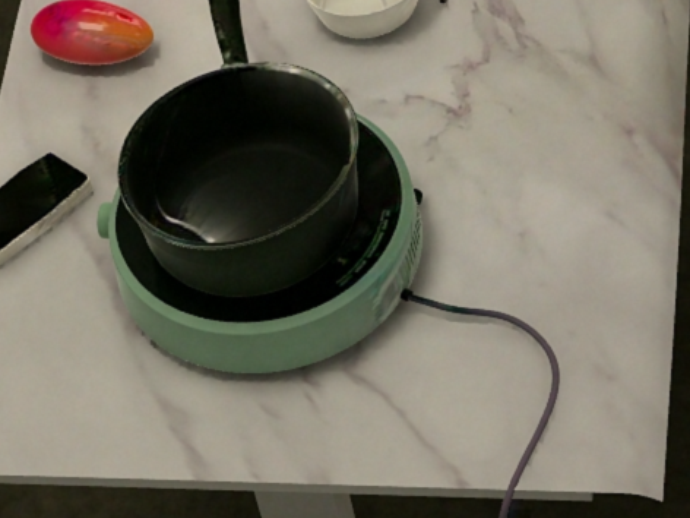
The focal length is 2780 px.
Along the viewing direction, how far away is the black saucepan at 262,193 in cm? Around 241 centimetres.
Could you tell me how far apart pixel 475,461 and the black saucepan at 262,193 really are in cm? I get 31 centimetres.
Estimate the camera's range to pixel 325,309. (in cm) It's 232 centimetres away.
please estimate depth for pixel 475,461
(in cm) Maybe 229 centimetres.
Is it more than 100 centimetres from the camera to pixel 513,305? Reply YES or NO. YES.
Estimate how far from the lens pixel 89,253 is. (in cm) 248 centimetres.
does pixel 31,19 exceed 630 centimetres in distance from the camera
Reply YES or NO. NO.
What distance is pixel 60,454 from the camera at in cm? Roughly 235 centimetres from the viewpoint.
